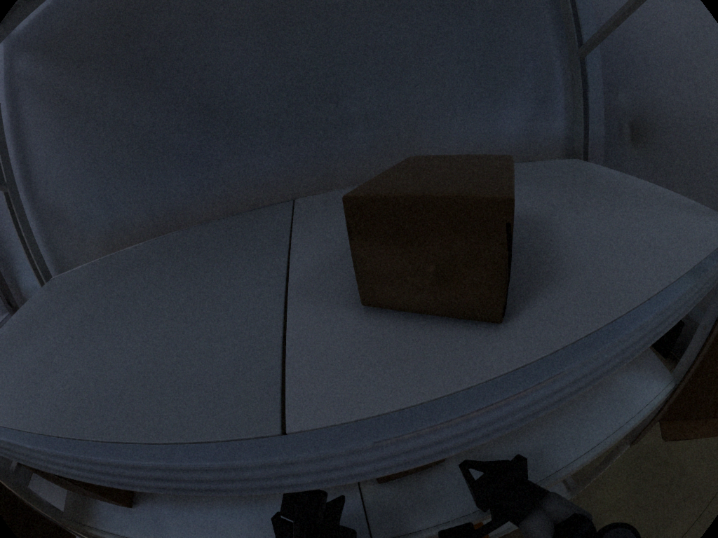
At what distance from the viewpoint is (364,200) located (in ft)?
0.56

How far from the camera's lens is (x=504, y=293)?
0.16 metres

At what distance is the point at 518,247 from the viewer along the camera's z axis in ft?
0.84

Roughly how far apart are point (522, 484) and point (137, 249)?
29.18 inches

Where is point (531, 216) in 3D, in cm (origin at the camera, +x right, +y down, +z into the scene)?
(20.5, -6.2, 31.3)

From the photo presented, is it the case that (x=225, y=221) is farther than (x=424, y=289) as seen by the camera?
Yes

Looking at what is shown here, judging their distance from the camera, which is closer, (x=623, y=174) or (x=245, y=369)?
(x=245, y=369)

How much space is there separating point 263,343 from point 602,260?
0.29 meters

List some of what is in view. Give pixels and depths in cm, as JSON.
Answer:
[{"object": "brown box", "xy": [456, 247], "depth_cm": 16.1}]

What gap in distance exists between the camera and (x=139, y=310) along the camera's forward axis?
0.27 metres

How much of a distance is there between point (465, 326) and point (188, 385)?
18.6 centimetres

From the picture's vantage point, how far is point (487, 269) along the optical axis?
0.16 metres

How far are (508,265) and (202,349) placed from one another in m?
0.21

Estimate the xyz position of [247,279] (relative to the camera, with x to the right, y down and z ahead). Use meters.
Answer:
(-0.111, 0.011, 0.286)

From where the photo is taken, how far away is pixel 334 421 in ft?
0.45

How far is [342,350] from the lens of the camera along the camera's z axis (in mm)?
181

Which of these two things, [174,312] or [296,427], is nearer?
[296,427]

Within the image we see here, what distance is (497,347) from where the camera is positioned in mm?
159
